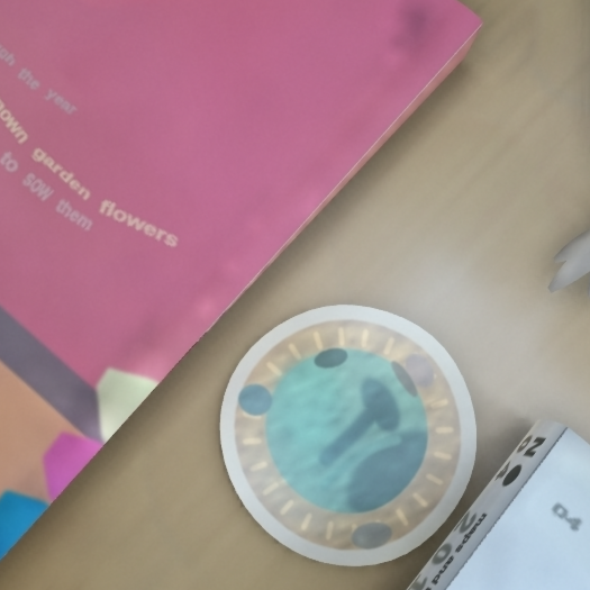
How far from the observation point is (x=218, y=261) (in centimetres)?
29.5

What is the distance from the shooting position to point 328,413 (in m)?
0.310

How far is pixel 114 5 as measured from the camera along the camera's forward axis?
0.296 m

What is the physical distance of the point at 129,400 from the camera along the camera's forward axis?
0.290 metres

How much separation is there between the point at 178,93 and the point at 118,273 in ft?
0.145

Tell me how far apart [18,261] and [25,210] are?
0.46 inches

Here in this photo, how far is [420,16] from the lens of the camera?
0.995ft

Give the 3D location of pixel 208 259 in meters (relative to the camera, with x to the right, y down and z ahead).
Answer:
(-0.020, -0.008, 0.295)

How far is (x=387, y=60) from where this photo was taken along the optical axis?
302mm

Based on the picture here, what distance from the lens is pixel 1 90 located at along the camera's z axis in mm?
292

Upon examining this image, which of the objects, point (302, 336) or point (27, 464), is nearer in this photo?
point (27, 464)

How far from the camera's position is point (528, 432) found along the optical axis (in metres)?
0.309

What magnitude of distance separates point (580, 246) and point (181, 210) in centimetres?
9.9

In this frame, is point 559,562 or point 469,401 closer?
point 559,562

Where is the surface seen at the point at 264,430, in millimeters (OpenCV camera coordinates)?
(-7, 33, 308)

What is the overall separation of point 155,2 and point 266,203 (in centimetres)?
5.4
